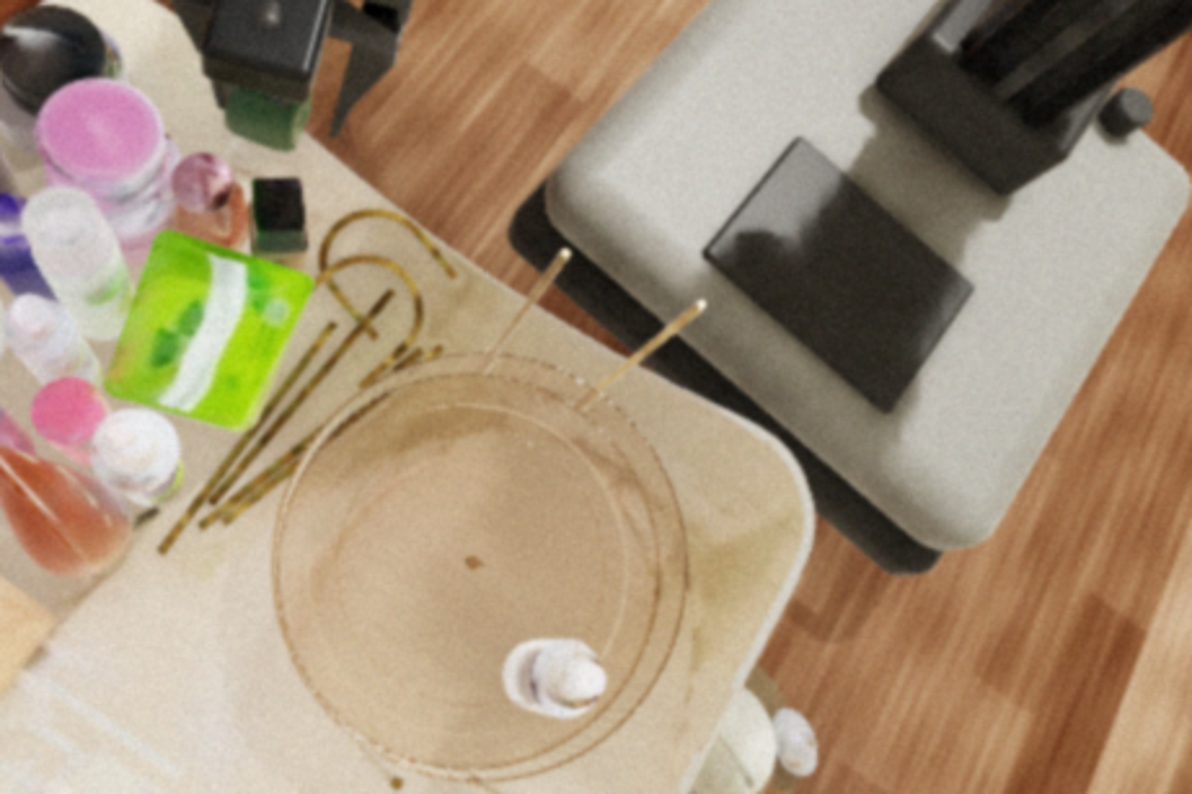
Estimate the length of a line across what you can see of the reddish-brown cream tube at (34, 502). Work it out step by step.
True size ≈ 4.3 cm
Edges: (19, 542), (51, 462)
Size in the image = √((51 - 19)² + (542 - 462)²) = 86 px
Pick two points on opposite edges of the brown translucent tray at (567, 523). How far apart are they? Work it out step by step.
True size ≈ 25.0 cm
Edges: (369, 384), (589, 750)
Size in the image = √((589 - 369)² + (750 - 384)²) = 427 px
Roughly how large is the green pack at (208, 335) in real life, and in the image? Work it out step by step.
True size ≈ 9.6 cm
Edges: (180, 415), (238, 251)
Size in the image = √((238 - 180)² + (415 - 251)²) = 174 px
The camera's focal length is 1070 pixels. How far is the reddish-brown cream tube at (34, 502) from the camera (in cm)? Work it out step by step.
Distance = focal length × true size / size in the image = 1070 × 4.3 / 86 = 53.5 cm
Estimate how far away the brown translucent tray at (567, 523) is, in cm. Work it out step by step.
Distance = focal length × true size / size in the image = 1070 × 25.0 / 427 = 62.6 cm
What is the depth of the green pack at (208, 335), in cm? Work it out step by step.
Distance = focal length × true size / size in the image = 1070 × 9.6 / 174 = 59.0 cm
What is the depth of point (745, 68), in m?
0.926
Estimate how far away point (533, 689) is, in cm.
56.3
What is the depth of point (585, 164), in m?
0.869
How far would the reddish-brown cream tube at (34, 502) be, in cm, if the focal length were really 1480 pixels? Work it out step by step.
Distance = focal length × true size / size in the image = 1480 × 4.3 / 86 = 74.0 cm
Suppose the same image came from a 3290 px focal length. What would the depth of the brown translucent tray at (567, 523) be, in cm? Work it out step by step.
Distance = focal length × true size / size in the image = 3290 × 25.0 / 427 = 192.6 cm
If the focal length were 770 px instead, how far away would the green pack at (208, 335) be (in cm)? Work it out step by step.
Distance = focal length × true size / size in the image = 770 × 9.6 / 174 = 42.5 cm
